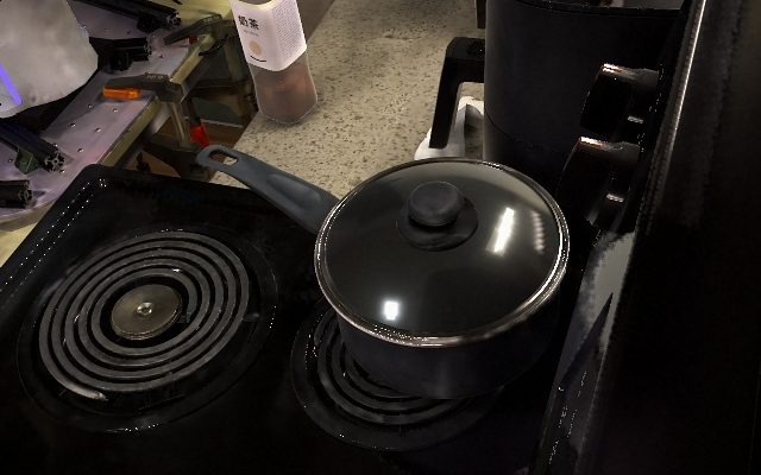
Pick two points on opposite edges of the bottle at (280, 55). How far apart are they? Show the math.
Physical size ≈ 6.7 cm
Edges: (248, 65), (306, 49)
Size in pixels = √((306 − 248)² + (65 − 49)²) = 60 px
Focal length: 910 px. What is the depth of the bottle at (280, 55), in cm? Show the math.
Depth = focal length × physical size / size in pixels = 910 × 6.7 / 60 = 101.6 cm
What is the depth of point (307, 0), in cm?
184.5
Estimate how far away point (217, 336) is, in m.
0.772
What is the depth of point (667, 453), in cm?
34.8
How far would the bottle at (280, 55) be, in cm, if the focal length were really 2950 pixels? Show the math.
Depth = focal length × physical size / size in pixels = 2950 × 6.7 / 60 = 329.4 cm
